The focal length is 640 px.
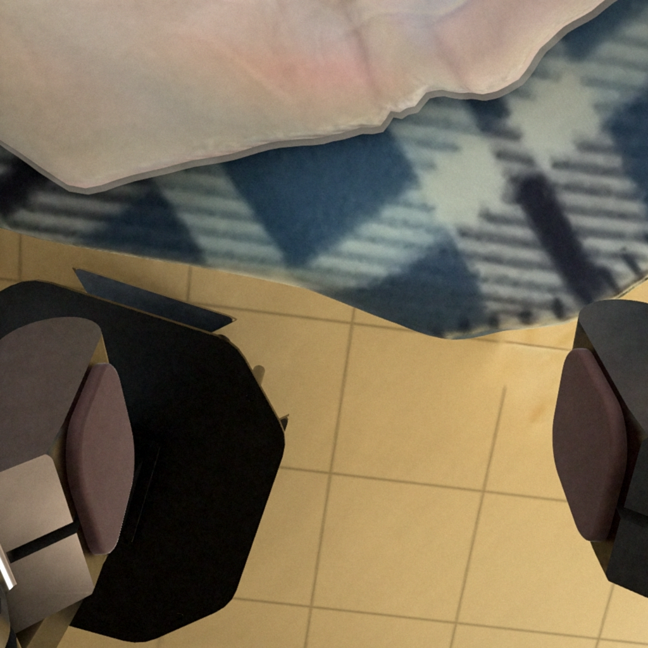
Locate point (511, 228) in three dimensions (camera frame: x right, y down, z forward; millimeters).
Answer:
(61, -31, 208)

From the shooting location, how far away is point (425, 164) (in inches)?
7.99

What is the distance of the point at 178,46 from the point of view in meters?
0.173

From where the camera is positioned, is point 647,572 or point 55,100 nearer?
point 647,572

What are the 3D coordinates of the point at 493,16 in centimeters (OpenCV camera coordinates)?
(4.4, -7.9, 16.4)

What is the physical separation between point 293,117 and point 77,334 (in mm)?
95

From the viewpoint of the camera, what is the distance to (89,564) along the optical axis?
11.2 cm

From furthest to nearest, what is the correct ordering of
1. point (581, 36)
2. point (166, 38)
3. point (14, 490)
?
point (581, 36) > point (166, 38) > point (14, 490)

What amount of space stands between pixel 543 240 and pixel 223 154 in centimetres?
10.7

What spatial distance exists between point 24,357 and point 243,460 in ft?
2.701

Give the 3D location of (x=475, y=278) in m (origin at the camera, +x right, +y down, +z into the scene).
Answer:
(0.051, -0.015, 0.212)

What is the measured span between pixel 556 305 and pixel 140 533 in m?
0.875

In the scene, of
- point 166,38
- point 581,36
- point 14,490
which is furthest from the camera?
point 581,36

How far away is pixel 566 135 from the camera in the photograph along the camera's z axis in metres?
0.201

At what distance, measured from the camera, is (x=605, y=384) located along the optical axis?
0.364ft

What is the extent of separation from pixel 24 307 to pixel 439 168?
800 millimetres

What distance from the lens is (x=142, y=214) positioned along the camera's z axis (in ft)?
0.678

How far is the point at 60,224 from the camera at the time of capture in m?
0.207

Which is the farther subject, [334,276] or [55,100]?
[334,276]

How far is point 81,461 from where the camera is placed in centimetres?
10.5

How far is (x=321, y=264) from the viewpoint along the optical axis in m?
0.211

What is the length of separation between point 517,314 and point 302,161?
0.289 ft

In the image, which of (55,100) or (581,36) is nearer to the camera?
(55,100)
